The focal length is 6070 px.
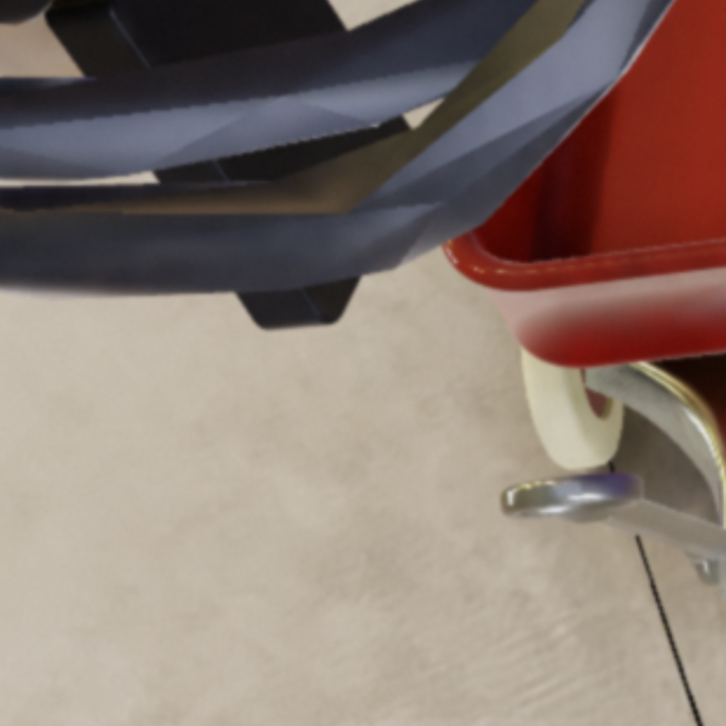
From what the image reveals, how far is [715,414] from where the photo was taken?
0.588m

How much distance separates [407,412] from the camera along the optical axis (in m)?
0.632

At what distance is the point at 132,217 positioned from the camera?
0.846 feet

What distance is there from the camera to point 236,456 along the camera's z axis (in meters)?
0.636

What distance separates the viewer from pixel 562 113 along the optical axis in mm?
250

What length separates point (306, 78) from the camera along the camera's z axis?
29.6cm

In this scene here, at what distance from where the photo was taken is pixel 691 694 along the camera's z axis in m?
0.593

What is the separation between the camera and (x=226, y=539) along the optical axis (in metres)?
0.629
